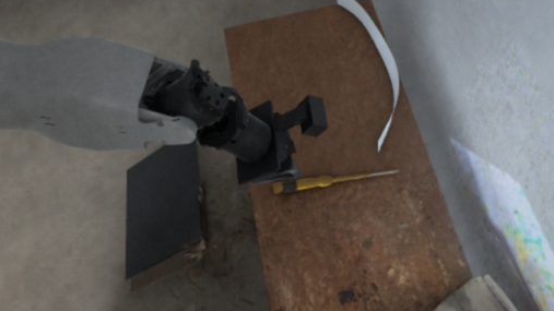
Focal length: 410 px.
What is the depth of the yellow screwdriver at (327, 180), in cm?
68.3
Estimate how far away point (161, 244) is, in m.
1.16
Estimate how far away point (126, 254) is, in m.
1.16
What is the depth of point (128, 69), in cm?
42.6
